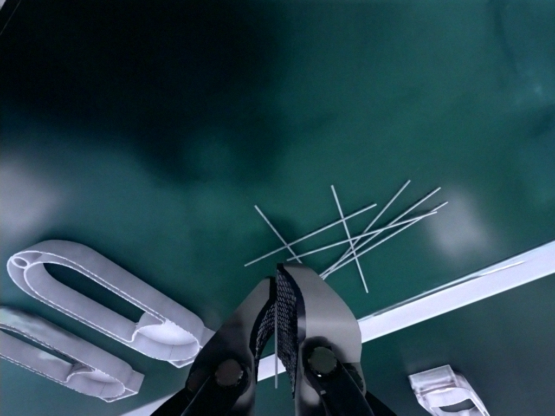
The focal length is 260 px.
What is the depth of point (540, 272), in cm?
20.7
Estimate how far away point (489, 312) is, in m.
0.255
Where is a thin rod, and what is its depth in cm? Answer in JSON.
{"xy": [282, 248], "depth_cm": 19.2}
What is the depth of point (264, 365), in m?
0.292
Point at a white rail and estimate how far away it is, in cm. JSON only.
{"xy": [376, 323], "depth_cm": 24.6}
